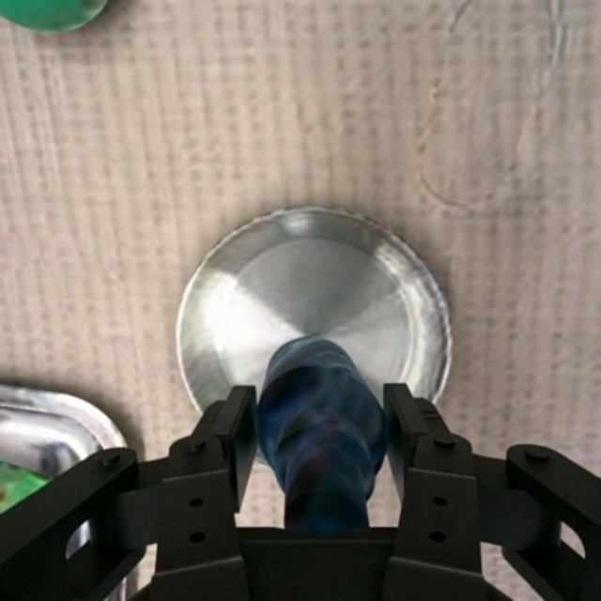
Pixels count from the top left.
Along the depth axis, the surface at (346, 285) lies beyond the blue bottle at (292, 404) by 12 cm.
In this photo, of the surface at (118, 523) and the surface at (441, 384), the more distant one is the surface at (441, 384).
From the lens, the surface at (427, 373) is about 25 cm away.
The estimated distance from the surface at (346, 285) to the surface at (313, 393) is 13 cm.
The vector from the blue bottle at (292, 404) to the surface at (569, 576) has a length of 7 cm.
The image puts the surface at (408, 339) at a depth of 26 cm.
In camera coordinates, the surface at (569, 576) has a depth of 9 cm.
The surface at (313, 393) has a depth from the camera of 13 cm.
